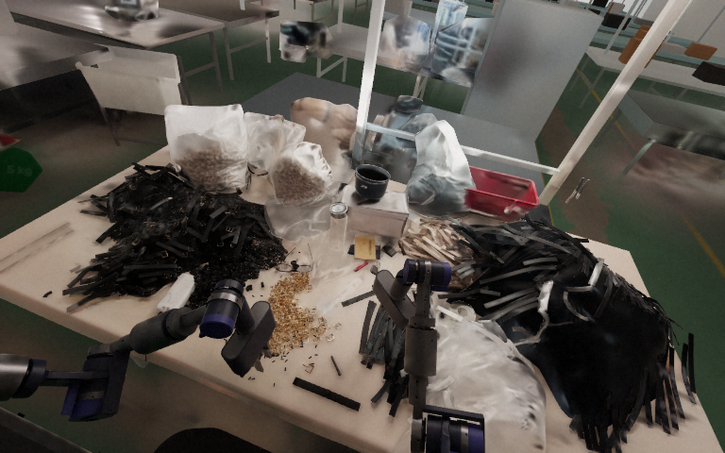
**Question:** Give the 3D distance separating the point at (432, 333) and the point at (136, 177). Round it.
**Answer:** 142 centimeters

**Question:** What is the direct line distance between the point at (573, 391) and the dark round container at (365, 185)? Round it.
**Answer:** 100 centimeters

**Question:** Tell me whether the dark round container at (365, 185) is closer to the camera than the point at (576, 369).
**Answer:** no

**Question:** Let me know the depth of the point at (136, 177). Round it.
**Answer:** 138 centimeters

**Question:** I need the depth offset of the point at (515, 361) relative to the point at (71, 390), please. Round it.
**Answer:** 30 centimeters

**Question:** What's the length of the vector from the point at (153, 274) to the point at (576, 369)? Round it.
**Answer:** 142 centimeters

